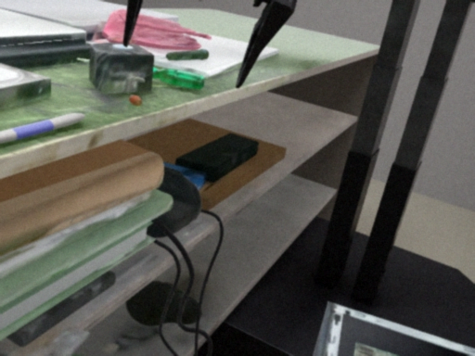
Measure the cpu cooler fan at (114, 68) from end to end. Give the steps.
Real span ≈ 7.4 cm
Edge pixels: (89, 68), (153, 68)
Span in the image = 153 - 89 = 64 px
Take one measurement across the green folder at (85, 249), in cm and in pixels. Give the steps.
Real span ≈ 2.3 cm
Edge pixels: (78, 237), (89, 256)
Span in the image = sqrt((89 - 78)^2 + (256 - 237)^2) = 22 px
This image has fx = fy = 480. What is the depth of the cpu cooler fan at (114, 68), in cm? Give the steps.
Depth = focal length * real span / span in the image = 480 * 7.4 / 64 = 55.5 cm
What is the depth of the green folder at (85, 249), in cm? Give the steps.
Depth = focal length * real span / span in the image = 480 * 2.3 / 22 = 50.2 cm
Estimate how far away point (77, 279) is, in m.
0.56
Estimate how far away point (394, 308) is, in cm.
113.8
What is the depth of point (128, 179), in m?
0.55
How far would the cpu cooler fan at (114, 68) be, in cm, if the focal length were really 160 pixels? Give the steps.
Depth = focal length * real span / span in the image = 160 * 7.4 / 64 = 18.5 cm
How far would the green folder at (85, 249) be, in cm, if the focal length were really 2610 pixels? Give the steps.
Depth = focal length * real span / span in the image = 2610 * 2.3 / 22 = 272.9 cm
